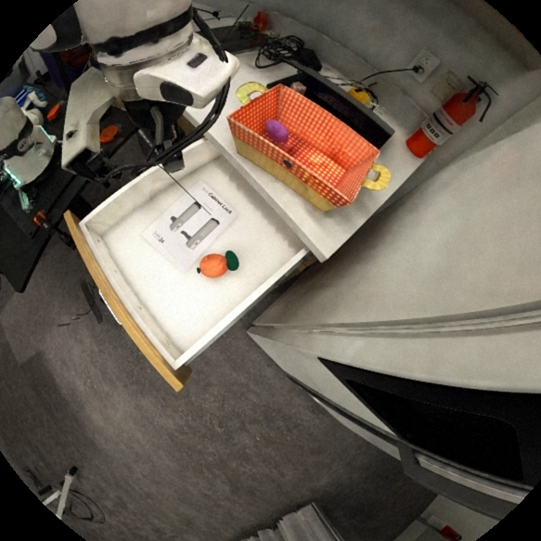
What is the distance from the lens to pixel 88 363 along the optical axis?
965 millimetres

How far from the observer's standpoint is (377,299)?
0.946 ft

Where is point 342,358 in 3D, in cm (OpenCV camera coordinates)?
(8.1, 10.1, 24.1)

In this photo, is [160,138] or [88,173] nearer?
[88,173]

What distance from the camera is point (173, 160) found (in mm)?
230

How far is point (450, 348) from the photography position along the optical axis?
122mm

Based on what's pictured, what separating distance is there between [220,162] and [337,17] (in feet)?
2.361

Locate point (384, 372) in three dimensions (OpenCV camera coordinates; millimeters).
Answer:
(98, 89, 170)

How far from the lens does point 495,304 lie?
10.5 centimetres

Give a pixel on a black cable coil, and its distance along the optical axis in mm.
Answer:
(301, 53), 573 mm

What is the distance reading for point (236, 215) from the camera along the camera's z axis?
578mm

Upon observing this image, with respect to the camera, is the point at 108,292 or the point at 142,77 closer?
the point at 142,77

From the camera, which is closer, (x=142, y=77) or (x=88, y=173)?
(x=142, y=77)

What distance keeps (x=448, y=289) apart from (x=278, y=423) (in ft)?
4.238

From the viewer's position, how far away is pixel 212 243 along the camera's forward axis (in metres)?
0.552

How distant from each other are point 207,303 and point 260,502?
148.6cm

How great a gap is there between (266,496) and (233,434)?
1.851ft

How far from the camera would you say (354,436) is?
118.4 cm

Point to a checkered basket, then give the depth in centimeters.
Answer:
[336, 156], 47.1 centimeters

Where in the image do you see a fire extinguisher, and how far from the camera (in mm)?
(438, 123), 443 mm
